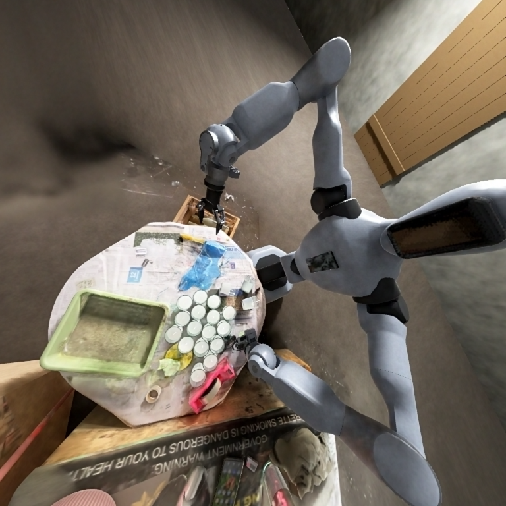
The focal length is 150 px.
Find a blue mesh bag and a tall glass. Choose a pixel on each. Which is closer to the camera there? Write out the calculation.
Blue mesh bag: at (211, 259), depth ≈ 88.1 cm
Tall glass: at (269, 476), depth ≈ 54.3 cm
Compare the depths: 54.3 < 88.1
Answer: tall glass
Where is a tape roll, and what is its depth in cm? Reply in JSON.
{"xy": [207, 398], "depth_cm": 63.1}
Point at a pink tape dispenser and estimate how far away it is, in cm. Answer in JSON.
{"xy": [224, 367], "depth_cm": 70.1}
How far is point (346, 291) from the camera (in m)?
0.516
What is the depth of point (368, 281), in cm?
46.8
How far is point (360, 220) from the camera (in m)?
0.488
